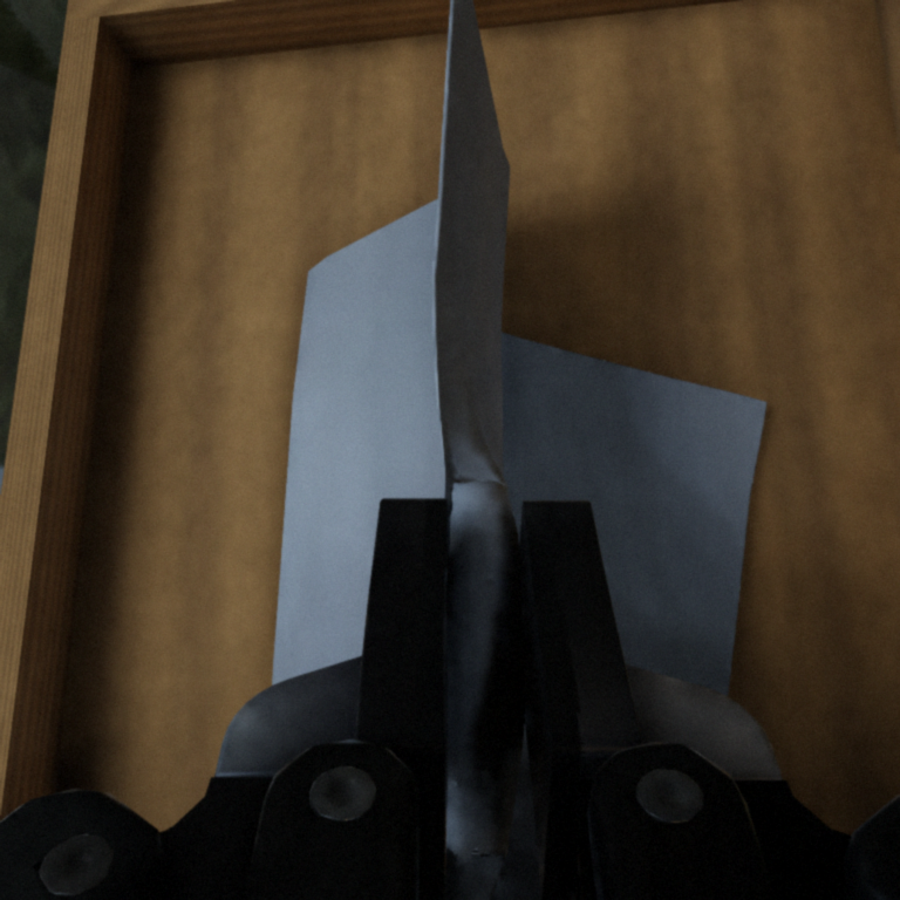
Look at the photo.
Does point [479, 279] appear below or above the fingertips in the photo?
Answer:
above
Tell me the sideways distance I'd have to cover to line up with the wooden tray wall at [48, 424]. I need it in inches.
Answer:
3.1 to the left
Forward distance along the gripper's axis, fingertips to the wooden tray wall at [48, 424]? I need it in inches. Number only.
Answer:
2.7
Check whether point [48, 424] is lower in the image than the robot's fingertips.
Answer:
no
